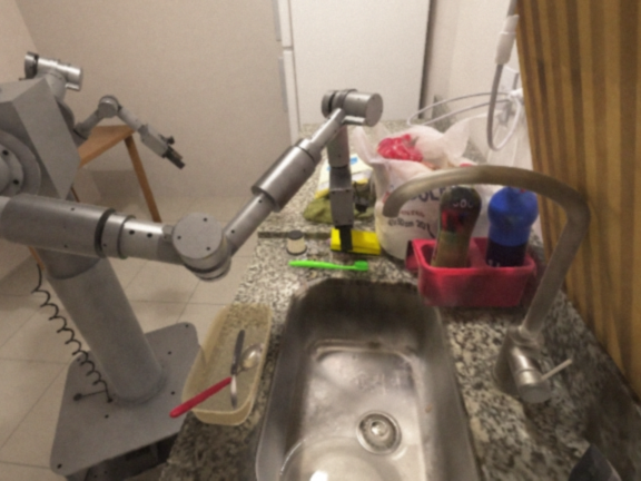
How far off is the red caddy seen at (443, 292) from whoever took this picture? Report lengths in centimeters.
Around 67.5 centimetres.
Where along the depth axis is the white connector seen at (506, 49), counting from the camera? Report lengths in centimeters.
Around 41.6 centimetres.
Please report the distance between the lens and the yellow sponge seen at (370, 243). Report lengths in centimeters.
Around 83.8 centimetres.
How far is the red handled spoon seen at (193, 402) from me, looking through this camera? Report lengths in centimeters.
Around 48.7 centimetres.
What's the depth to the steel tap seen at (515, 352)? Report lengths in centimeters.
Around 50.7 centimetres.
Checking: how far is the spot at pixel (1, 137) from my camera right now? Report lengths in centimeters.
Around 60.5 centimetres.
